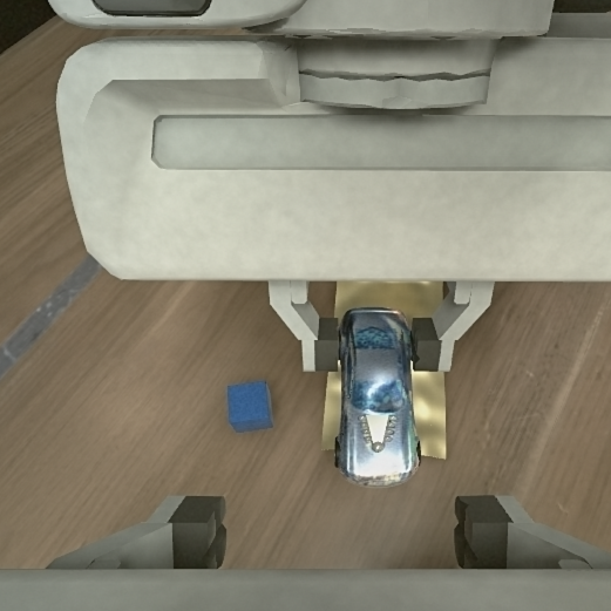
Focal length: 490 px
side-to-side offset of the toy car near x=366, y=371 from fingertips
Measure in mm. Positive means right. +10
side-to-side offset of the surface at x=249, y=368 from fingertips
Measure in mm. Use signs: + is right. -66
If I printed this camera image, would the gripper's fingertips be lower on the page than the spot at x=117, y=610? no
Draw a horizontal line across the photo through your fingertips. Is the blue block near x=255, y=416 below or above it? above
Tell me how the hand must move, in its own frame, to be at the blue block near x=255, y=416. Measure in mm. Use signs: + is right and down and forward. [-54, +22, +172]
